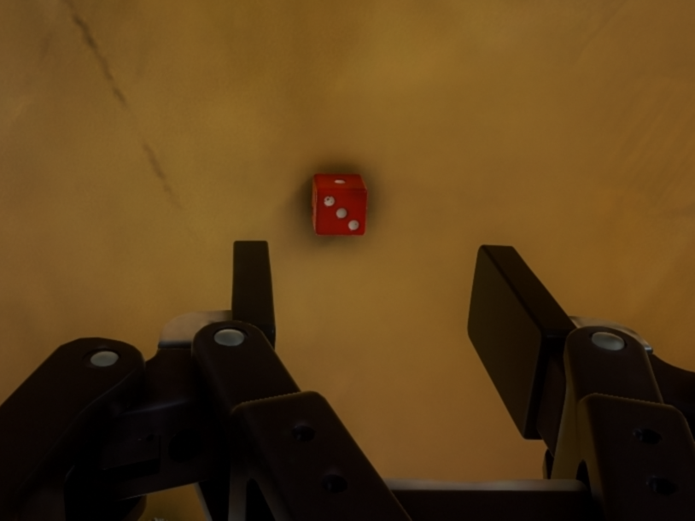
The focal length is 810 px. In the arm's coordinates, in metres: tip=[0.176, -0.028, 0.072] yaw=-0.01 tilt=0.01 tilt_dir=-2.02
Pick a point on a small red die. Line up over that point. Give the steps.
Small red die: at (341, 196)
Spot straight below the gripper: (331, 171)
Offset right in the image ≈ 0.001 m
Offset up in the image ≈ -0.002 m
Image right, in the arm's axes = (cos(yaw), sin(yaw)) = (cos(-0.01), sin(-0.01)) = (1.000, -0.010)
Image up, in the arm's axes = (-sin(yaw), cos(yaw)) = (0.010, 1.000)
Move = offset right · image right + offset up · image up = 0.001 · (1.000, -0.010) + (-0.002) · (0.010, 1.000) = (0.001, -0.002) m
Target = tip + move = (0.176, -0.028) + (0.001, -0.002) = (0.177, -0.030) m
Distance to move = √(0.001² + (-0.002)²) = 0.002 m
Already lined up (within 0.02 m)? 0.002 < 0.02, so yes
